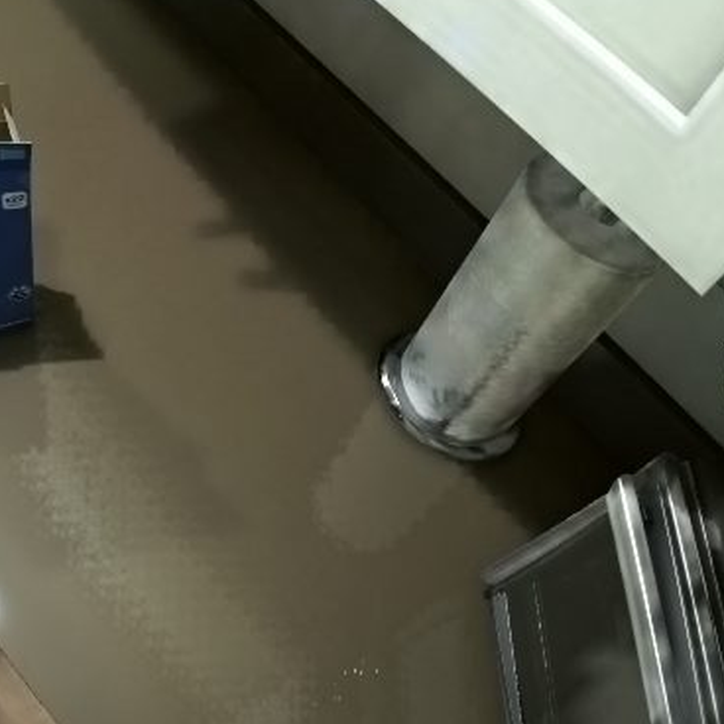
The z-distance from the camera to the paper towel holder near (x=502, y=443) is 30 inches.
The nearer to the camera, of the spot at pixel (x=219, y=138) and the gray cylinder near (x=520, y=339), is the gray cylinder near (x=520, y=339).
A string stretched from the gray cylinder near (x=520, y=339) to the spot at pixel (x=219, y=138) would measure 20 inches.
In this photo, of the spot at pixel (x=63, y=366) and the spot at pixel (x=158, y=16), the one closer to the camera is the spot at pixel (x=63, y=366).
